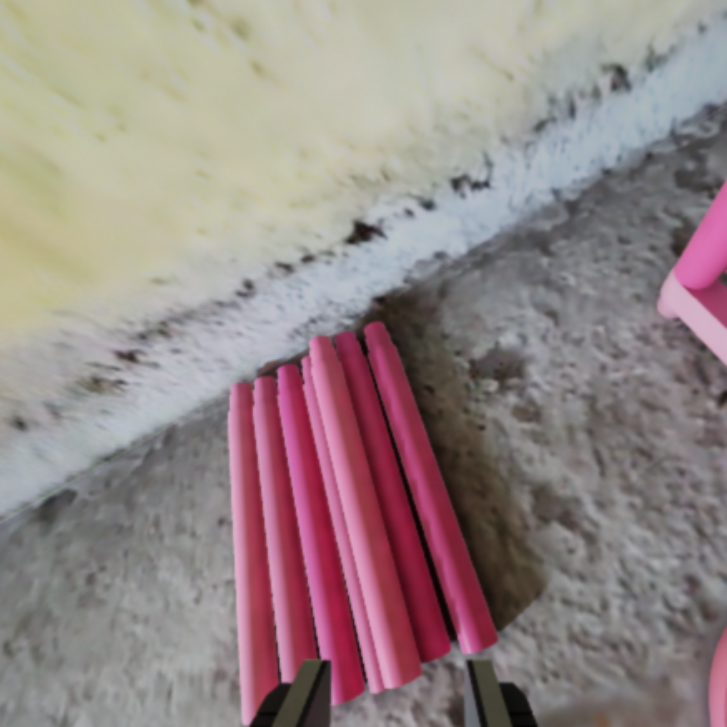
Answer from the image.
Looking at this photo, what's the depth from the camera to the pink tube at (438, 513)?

That's 28.2 cm.

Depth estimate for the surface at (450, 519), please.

Its depth is about 28.1 cm.

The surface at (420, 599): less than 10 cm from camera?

no

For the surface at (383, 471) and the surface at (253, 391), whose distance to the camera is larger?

The surface at (253, 391), by depth.

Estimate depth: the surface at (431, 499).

About 28.6 cm from the camera.

